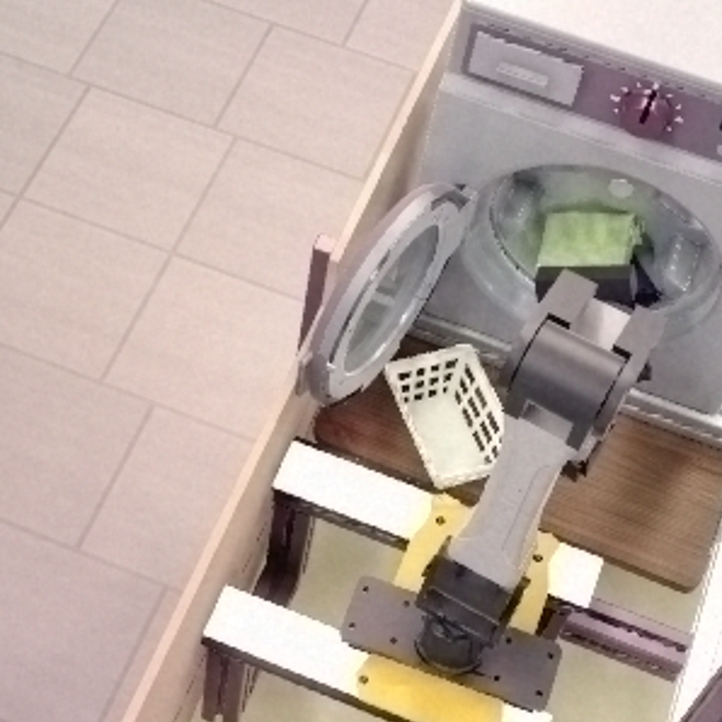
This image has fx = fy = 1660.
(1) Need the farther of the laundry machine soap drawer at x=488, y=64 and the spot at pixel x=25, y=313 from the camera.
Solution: the spot at pixel x=25, y=313
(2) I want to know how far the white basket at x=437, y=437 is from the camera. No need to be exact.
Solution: 1.8 m
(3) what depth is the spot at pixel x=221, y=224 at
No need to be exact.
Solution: 3.0 m
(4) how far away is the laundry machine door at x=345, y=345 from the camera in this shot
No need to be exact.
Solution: 1.6 m
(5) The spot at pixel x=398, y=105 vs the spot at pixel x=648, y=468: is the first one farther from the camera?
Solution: yes
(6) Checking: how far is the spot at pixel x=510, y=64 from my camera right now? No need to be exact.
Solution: 1.5 m
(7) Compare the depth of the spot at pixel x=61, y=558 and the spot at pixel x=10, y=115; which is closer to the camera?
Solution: the spot at pixel x=61, y=558
